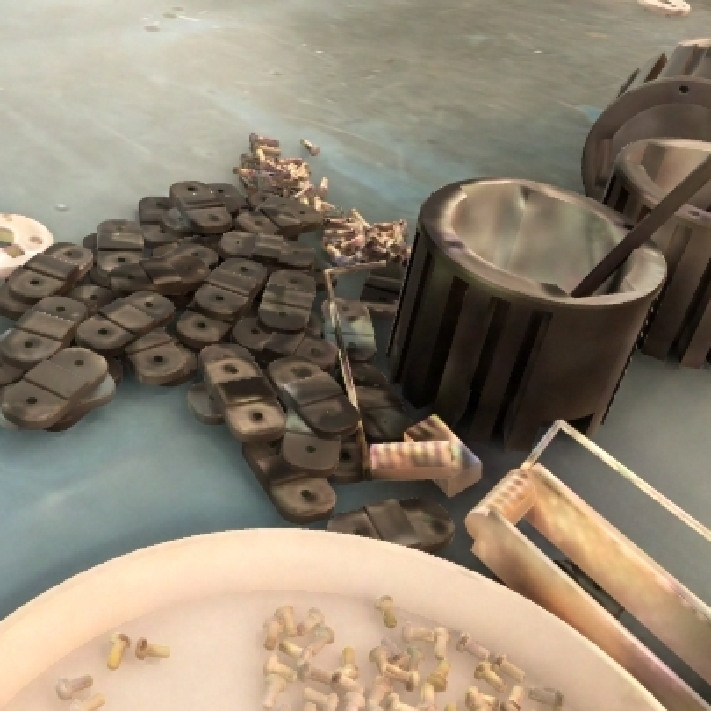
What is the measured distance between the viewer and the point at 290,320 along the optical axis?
8.32 inches

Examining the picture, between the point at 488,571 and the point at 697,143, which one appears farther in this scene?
the point at 697,143

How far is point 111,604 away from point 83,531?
0.071 feet

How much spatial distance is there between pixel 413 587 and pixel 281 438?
42 mm

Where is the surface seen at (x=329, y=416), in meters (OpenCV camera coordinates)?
(-0.005, 0.012, 0.188)

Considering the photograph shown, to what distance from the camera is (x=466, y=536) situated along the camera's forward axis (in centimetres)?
18.1

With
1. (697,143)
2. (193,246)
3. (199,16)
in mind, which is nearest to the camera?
(193,246)

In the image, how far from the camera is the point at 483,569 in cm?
17.5

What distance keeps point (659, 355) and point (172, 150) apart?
149 millimetres

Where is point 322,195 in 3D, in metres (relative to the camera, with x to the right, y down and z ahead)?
(-0.010, -0.046, 0.274)

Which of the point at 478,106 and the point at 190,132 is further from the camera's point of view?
the point at 478,106

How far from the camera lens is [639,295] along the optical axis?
0.19 metres

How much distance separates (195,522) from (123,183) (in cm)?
12.6

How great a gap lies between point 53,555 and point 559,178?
212 mm

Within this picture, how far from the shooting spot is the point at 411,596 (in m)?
0.16

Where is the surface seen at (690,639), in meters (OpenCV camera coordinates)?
(0.054, 0.046, 0.162)

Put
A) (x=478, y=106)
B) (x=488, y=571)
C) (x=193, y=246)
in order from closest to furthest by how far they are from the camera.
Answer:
(x=488, y=571), (x=193, y=246), (x=478, y=106)

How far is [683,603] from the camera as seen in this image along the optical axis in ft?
0.53

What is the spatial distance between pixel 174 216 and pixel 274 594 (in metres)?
0.12

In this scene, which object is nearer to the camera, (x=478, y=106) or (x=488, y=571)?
(x=488, y=571)

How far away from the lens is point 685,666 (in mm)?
167

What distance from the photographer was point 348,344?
217 millimetres

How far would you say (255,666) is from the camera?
14.8cm
